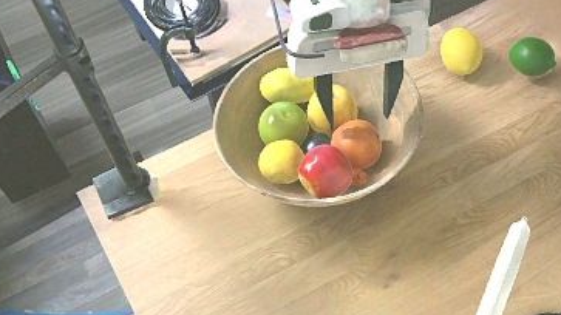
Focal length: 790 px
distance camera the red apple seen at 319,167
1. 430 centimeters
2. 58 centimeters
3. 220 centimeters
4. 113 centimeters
4. 113 centimeters

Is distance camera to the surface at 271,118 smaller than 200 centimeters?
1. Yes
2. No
1. Yes

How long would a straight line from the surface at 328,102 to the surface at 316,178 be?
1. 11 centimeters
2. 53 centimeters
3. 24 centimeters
1. 11 centimeters

